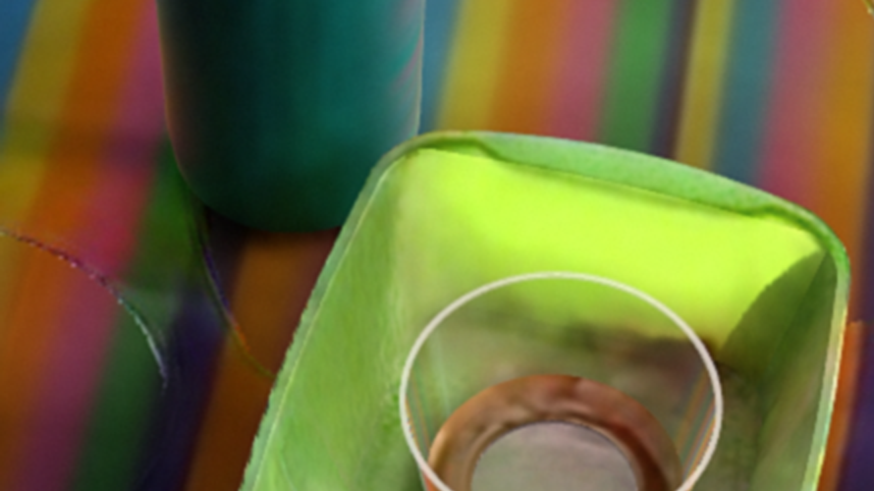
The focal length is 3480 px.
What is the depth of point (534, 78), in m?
1.337
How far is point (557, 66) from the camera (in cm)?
134.1
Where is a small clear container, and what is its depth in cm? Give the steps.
Pixel: (532, 369)
Edge pixels: (419, 476), (716, 376)
Span in pixels = √((716 - 419)² + (476 - 376)²) = 313 px
Physical span ≈ 11.0 cm
Distance from the camera = focal length × physical span / span in pixels = 3480 × 11.0 / 313 = 122.3 cm
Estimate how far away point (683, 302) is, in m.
1.240
